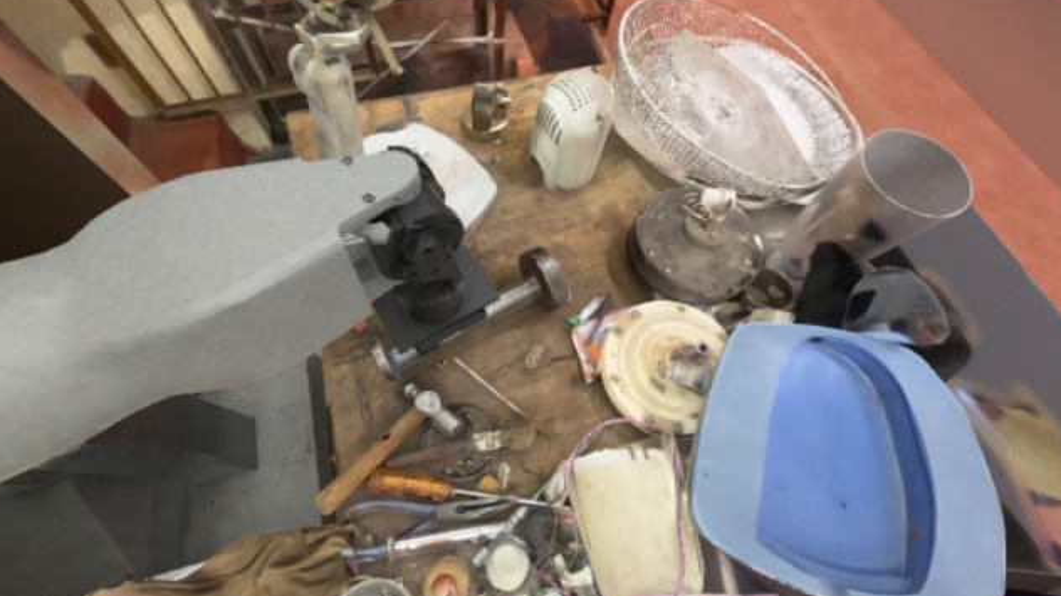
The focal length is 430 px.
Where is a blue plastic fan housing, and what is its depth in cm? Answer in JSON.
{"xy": [845, 445], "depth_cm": 40.1}
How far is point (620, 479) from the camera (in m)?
0.40
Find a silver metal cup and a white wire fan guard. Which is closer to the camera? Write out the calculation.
Silver metal cup: at (897, 172), depth ≈ 51.5 cm
White wire fan guard: at (690, 103), depth ≈ 71.8 cm
Depths: 51.5 < 71.8
Answer: silver metal cup
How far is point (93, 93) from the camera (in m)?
1.26
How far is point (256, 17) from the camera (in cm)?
123.9
